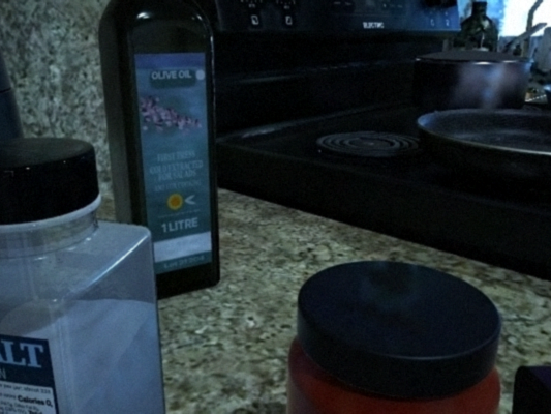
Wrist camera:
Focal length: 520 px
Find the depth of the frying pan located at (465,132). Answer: 71.1 centimeters
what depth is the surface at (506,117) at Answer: 71.6 centimeters
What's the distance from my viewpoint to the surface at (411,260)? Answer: 50.2 centimeters
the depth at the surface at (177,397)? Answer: 31.0 centimeters
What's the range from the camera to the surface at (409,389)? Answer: 14.9 centimeters
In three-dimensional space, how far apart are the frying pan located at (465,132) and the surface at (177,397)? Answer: 55.4 centimeters
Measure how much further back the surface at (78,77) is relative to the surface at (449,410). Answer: 48.7 centimeters
